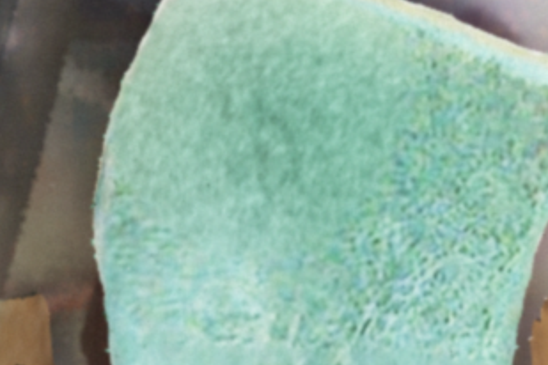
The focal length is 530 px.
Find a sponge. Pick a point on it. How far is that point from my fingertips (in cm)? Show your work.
Where the fingertips would meet: pixel (295, 328), depth: about 8.6 cm
Sponge: pixel (407, 151), depth: about 7.3 cm
Forward = object depth - fingertip depth = 7.3 - 8.6 = -1.3 cm
Right of the fingertips: about 1.6 cm
Down from the fingertips: about -2.9 cm
Distance = sqrt(forward^2 + right^2 + down^2) = sqrt((-1.3)^2 + 1.6^2 + (-2.9)^2) = 3.6 cm
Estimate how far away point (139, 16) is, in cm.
10.4
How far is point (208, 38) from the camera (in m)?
0.077
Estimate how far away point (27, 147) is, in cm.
10.1
